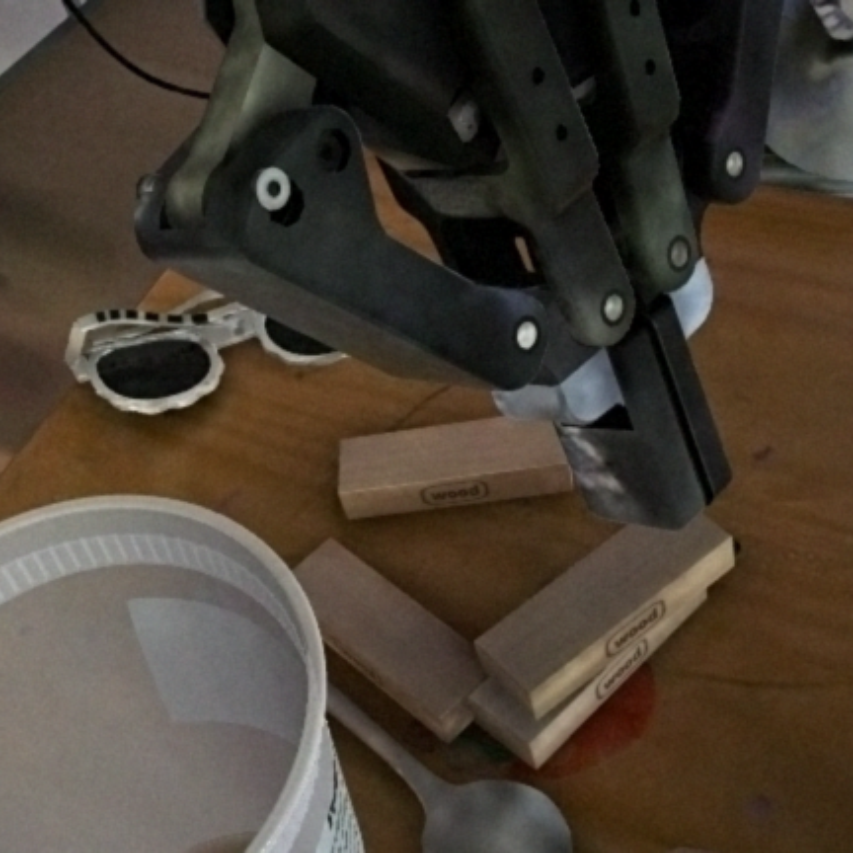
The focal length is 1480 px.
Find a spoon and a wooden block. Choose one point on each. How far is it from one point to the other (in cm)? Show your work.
Spoon: pixel (512, 804), depth: about 40.9 cm
Wooden block: pixel (510, 451), depth: about 48.1 cm
Offset in the image plane: about 9.7 cm
Depth offset = 48.1 - 40.9 = 7.2 cm
Total distance = sqrt(offset in the image plane^2 + depth offset^2) = sqrt(9.7^2 + 7.2^2) = 12.1 cm
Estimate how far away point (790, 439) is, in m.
0.472
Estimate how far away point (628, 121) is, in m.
0.219
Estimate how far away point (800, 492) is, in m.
0.458
